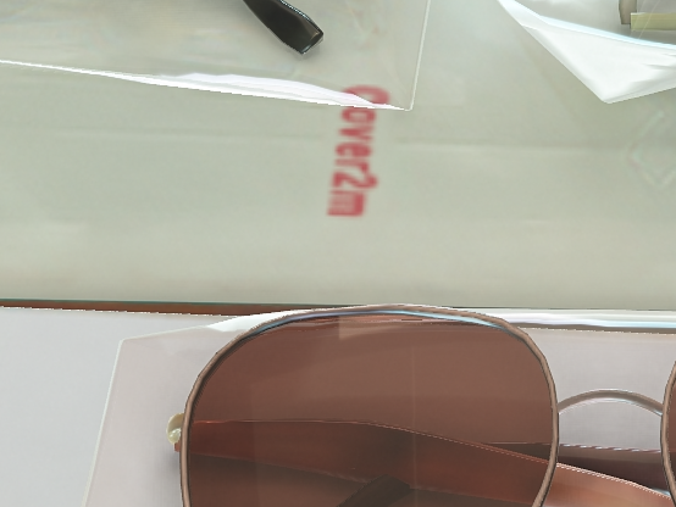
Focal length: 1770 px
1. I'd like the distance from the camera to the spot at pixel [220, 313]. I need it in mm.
Approximately 331 millimetres.
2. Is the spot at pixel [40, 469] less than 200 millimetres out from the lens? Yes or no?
No.
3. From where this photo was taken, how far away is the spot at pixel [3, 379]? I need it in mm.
Approximately 317 millimetres.
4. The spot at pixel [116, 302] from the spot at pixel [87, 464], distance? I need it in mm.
Approximately 40 millimetres.
